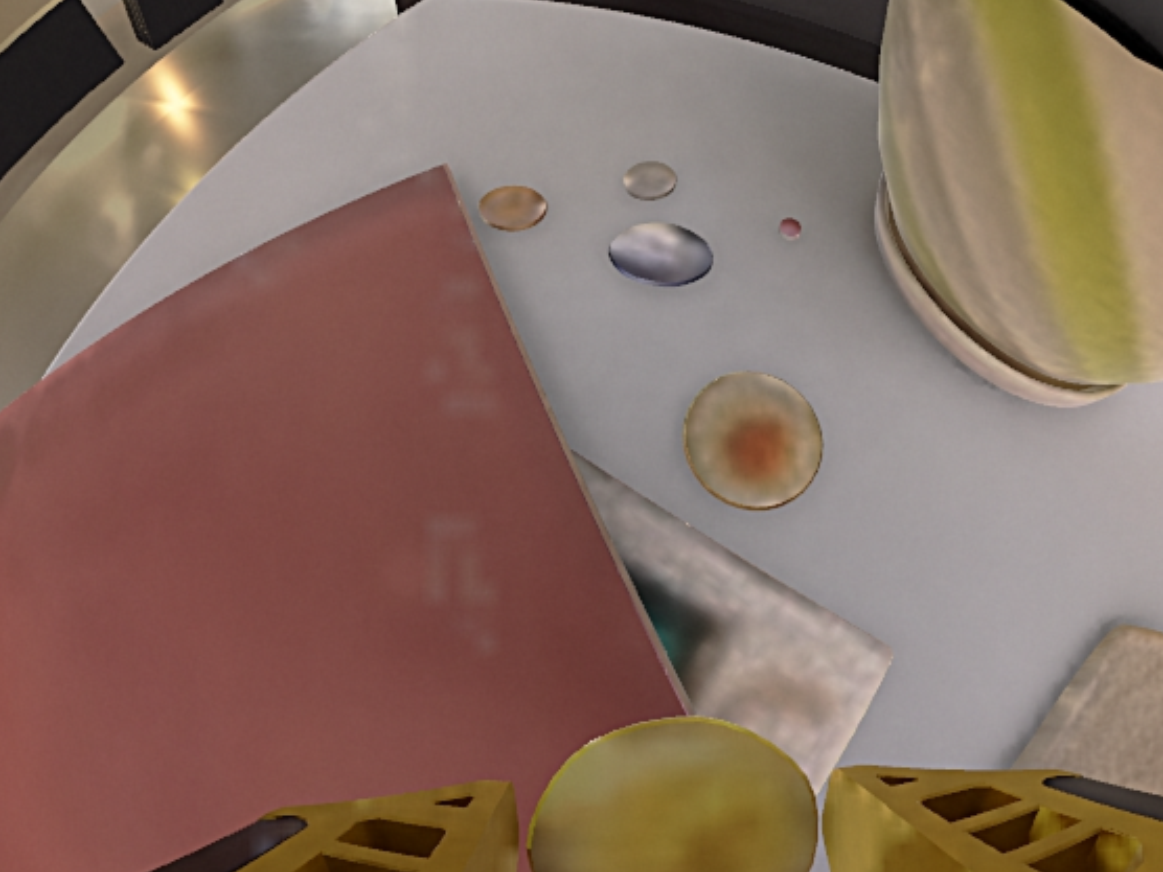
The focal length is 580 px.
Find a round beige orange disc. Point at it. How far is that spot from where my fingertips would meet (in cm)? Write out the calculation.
Where the fingertips would meet: pixel (675, 803), depth: about 7.4 cm
Round beige orange disc: pixel (739, 425), depth: about 17.9 cm
Forward = object depth - fingertip depth = 17.9 - 7.4 = 10.5 cm
Right of the fingertips: about 2.9 cm
Down from the fingertips: about -5.4 cm
Total distance = sqrt(forward^2 + right^2 + down^2) = sqrt(10.5^2 + 2.9^2 + (-5.4)^2) = 12.2 cm
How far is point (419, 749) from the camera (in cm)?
12.6
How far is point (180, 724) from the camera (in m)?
0.12
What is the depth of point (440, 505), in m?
0.16
